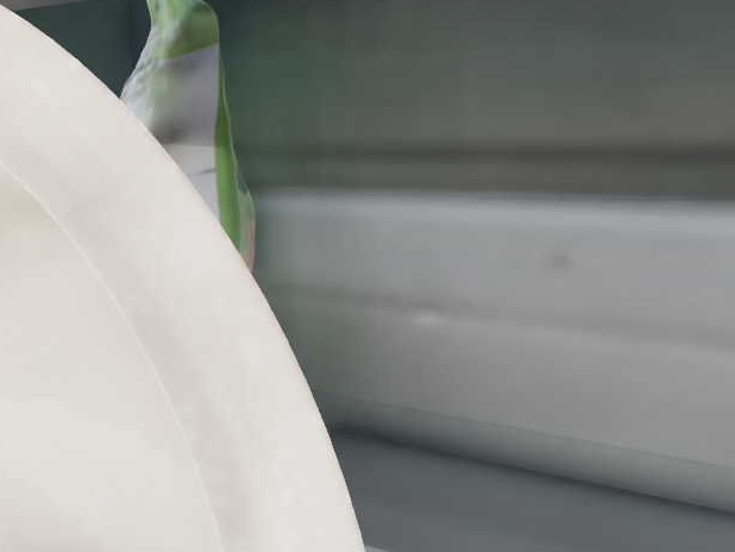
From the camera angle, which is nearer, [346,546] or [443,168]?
[346,546]

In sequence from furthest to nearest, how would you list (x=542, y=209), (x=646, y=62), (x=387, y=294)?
(x=387, y=294) > (x=542, y=209) > (x=646, y=62)

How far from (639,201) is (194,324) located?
0.304 m

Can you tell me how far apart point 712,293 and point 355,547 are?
303mm

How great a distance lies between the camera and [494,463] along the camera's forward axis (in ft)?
1.271

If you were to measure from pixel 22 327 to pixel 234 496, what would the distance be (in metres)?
0.089

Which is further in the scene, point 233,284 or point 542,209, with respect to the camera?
point 542,209

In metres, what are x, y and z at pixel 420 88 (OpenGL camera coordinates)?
(0.024, 0.087, -0.383)

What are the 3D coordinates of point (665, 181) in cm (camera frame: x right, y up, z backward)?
(11.7, 3.8, -34.0)

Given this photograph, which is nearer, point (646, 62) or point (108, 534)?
point (108, 534)

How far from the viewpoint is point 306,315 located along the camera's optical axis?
42.6cm

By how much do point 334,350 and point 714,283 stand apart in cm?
17.5

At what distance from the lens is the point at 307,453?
0.216 feet

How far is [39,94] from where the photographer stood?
0.244 ft

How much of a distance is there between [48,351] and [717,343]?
0.899 ft

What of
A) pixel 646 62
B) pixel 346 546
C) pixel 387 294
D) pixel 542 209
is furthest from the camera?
pixel 387 294

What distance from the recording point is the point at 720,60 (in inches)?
12.81

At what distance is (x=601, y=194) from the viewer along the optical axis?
0.352 m

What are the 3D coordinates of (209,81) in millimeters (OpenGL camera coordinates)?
(-67, 83, -345)

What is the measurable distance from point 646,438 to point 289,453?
0.316m

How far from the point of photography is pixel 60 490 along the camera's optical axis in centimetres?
14.2

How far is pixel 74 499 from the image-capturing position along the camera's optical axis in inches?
5.52

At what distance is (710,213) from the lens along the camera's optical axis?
33.4 cm
